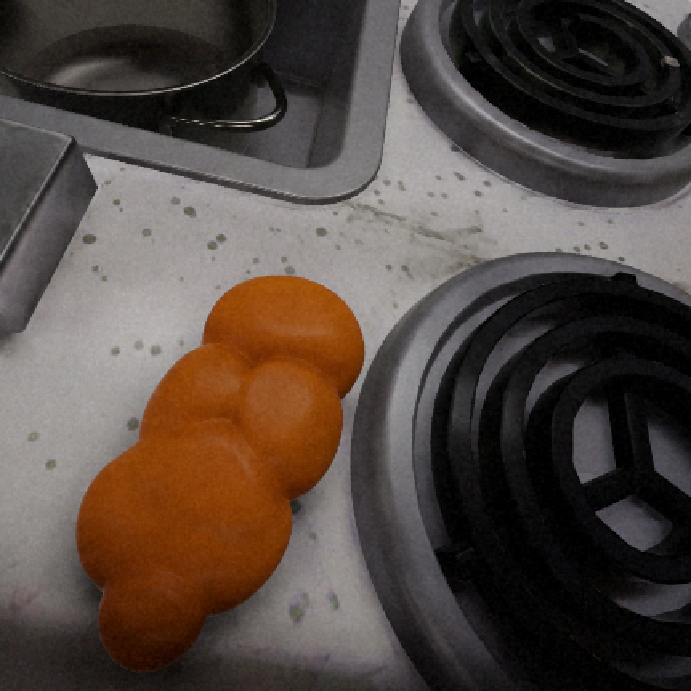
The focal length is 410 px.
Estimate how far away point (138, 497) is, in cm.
7.0
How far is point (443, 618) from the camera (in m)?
0.08
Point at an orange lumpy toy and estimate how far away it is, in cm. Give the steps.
Position in the image: (149, 518)
Edge pixels: (102, 644), (338, 296)
Size in pixels = √((338 − 102)² + (644 − 296)²) = 420 px
Real size ≈ 7.5 cm
Depth = focal length × real size ÷ size in pixels = 410 × 7.5 ÷ 420 = 7.3 cm
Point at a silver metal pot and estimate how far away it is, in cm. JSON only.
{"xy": [100, 13], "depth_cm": 21.8}
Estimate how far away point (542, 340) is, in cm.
10.0
